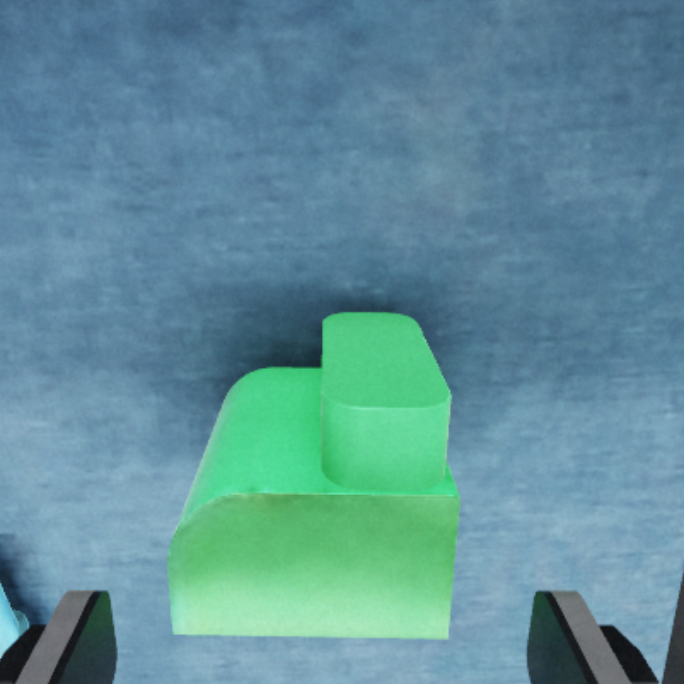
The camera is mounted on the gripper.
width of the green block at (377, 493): 5.7 cm
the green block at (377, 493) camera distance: 11.1 cm
